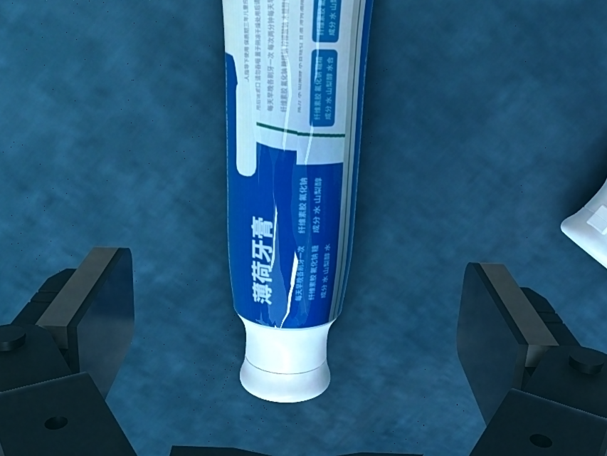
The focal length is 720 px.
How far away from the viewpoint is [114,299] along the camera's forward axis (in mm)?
136

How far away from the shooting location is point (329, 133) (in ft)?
0.700

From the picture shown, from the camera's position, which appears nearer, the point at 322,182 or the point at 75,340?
the point at 75,340

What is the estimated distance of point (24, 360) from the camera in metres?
0.102

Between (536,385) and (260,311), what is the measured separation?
0.440 feet

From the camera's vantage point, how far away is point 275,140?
0.211 m

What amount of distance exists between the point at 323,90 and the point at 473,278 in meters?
0.089

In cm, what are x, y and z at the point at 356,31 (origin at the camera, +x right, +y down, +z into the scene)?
(1.6, -5.8, 21.3)

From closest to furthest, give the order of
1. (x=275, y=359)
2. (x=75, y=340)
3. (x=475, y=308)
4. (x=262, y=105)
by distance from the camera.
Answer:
(x=75, y=340) < (x=475, y=308) < (x=262, y=105) < (x=275, y=359)

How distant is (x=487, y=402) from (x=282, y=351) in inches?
4.41

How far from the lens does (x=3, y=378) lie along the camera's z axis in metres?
0.097

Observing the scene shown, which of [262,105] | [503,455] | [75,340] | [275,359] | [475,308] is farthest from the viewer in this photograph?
[275,359]

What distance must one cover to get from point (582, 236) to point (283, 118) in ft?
0.335

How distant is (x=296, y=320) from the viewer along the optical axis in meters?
0.226

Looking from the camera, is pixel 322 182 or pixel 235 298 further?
pixel 235 298

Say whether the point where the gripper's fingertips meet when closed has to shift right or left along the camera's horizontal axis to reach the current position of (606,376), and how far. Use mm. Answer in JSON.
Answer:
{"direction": "right", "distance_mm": 46}

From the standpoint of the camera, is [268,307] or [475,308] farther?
[268,307]

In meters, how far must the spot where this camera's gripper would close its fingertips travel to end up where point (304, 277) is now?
0.068

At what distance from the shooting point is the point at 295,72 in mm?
209

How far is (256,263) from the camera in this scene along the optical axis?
222 mm

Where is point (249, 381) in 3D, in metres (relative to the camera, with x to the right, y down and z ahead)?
(-0.018, 0.052, 0.243)

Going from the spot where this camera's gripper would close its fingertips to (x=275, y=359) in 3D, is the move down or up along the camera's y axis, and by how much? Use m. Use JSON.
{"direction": "down", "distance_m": 0.029}

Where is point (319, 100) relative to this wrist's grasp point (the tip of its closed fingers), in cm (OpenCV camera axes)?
(0.6, -5.2, 5.8)

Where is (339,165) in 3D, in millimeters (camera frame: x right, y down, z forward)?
(11, -19, 218)

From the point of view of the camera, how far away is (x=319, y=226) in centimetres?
21.9

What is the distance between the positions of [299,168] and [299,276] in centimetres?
3.4
